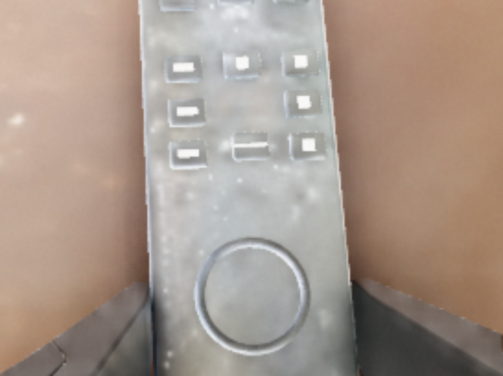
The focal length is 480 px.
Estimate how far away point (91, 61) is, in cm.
12.9
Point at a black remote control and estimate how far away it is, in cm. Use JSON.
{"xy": [253, 345], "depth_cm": 9.7}
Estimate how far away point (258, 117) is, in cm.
10.3
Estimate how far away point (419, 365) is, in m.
0.08
